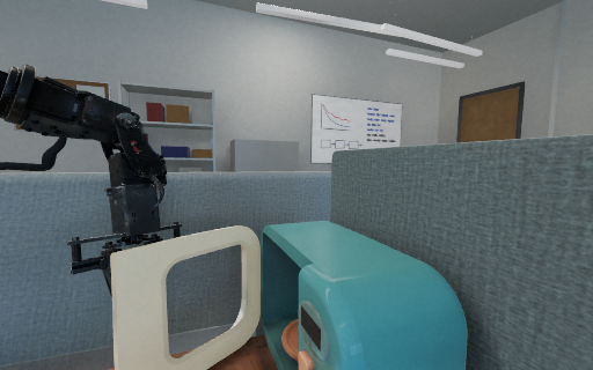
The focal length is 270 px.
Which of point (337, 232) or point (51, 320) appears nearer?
point (337, 232)

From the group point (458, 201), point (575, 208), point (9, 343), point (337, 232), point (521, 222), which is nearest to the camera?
point (575, 208)

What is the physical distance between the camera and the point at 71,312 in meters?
0.351

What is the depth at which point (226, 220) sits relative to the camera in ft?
1.427

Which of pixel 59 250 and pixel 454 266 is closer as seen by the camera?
pixel 454 266

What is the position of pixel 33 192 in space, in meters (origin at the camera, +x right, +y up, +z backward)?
(-0.345, -0.010, -0.351)

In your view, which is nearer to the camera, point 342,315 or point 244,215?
point 342,315

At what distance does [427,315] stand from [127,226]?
248 millimetres

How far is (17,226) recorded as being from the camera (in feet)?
1.121

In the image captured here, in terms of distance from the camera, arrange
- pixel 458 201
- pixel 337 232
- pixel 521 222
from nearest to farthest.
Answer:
pixel 521 222
pixel 458 201
pixel 337 232

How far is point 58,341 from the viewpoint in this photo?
1.126 ft

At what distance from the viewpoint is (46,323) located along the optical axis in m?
0.341

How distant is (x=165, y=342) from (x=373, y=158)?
0.285 meters

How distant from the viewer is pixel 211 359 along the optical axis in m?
0.305

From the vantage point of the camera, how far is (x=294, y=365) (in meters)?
0.284

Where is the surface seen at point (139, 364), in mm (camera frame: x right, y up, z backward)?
(-144, -165, -246)

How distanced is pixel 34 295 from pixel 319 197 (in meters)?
0.424

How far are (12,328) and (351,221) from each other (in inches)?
17.28

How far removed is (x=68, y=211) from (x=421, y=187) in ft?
1.433

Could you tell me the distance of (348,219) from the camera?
0.349 meters

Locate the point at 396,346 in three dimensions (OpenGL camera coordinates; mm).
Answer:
(59, -95, -157)

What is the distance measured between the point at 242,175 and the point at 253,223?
0.084 metres

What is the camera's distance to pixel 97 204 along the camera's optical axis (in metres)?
0.375
